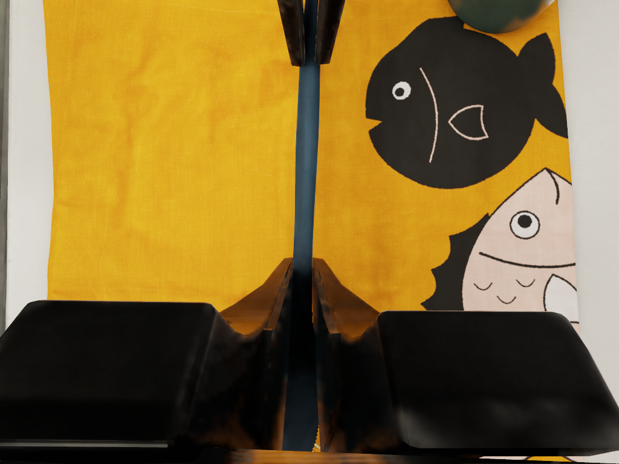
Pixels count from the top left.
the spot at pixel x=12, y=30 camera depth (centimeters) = 28.9
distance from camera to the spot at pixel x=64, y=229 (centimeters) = 27.9
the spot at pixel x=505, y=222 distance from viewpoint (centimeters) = 27.8
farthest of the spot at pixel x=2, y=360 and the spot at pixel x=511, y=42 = spot at pixel x=511, y=42
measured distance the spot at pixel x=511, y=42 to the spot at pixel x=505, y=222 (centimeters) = 14.6
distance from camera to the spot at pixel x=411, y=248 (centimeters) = 27.6
